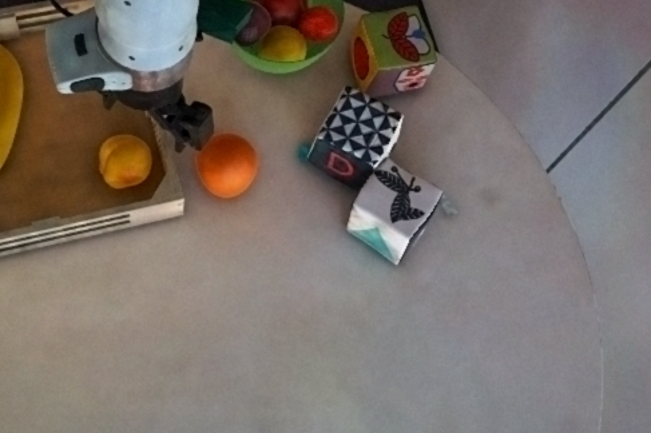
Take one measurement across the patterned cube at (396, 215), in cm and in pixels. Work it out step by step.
True size ~ 10.5 cm
Edge pixels: (374, 248), (423, 177)
Size in pixels = sqrt((423 - 374)**2 + (248 - 177)**2) = 86 px
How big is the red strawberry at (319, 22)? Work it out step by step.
True size ~ 4.6 cm
Edge pixels: (299, 28), (336, 19)
Size in pixels = sqrt((336 - 299)**2 + (28 - 19)**2) = 38 px
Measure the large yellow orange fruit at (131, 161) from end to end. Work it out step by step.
True size ~ 5.8 cm
Edge pixels: (100, 161), (152, 161)
Size in pixels = 152 - 100 = 52 px
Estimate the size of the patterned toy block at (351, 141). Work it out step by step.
True size ~ 11.1 cm
Edge pixels: (329, 176), (378, 100)
Size in pixels = sqrt((378 - 329)**2 + (176 - 100)**2) = 90 px
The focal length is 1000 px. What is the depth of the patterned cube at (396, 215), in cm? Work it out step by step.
Distance = focal length * true size / size in pixels = 1000 * 10.5 / 86 = 122.1 cm
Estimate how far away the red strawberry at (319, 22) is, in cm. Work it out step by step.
Distance = focal length * true size / size in pixels = 1000 * 4.6 / 38 = 121.1 cm
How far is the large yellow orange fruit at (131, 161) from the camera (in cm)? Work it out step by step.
Distance = focal length * true size / size in pixels = 1000 * 5.8 / 52 = 111.5 cm
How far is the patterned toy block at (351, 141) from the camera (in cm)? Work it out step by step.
Distance = focal length * true size / size in pixels = 1000 * 11.1 / 90 = 123.3 cm
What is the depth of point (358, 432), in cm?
111.6
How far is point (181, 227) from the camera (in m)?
1.170
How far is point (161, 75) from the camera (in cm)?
89.6
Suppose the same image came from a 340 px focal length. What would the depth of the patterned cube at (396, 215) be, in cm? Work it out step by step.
Distance = focal length * true size / size in pixels = 340 * 10.5 / 86 = 41.5 cm
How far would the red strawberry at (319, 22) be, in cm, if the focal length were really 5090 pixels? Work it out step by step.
Distance = focal length * true size / size in pixels = 5090 * 4.6 / 38 = 616.2 cm
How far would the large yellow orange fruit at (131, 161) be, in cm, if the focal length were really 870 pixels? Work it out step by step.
Distance = focal length * true size / size in pixels = 870 * 5.8 / 52 = 97.0 cm
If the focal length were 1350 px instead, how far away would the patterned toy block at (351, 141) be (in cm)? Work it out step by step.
Distance = focal length * true size / size in pixels = 1350 * 11.1 / 90 = 166.5 cm
